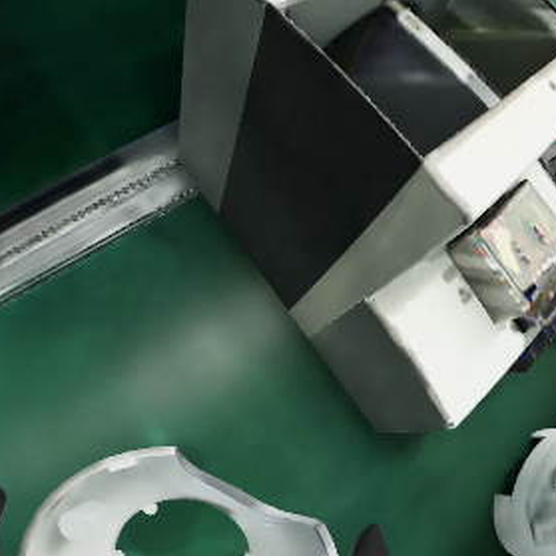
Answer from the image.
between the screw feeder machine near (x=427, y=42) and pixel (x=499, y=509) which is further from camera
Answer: Pixel (x=499, y=509).
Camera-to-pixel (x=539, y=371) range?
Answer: Around 25.7 cm.
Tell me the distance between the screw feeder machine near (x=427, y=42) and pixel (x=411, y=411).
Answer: Around 13.4 cm.
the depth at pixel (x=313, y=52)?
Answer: Around 11.4 cm.
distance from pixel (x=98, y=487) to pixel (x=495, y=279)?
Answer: Around 14.2 cm.
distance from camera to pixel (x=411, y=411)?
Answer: Around 18.1 cm.
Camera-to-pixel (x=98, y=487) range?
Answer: Around 11.4 cm.
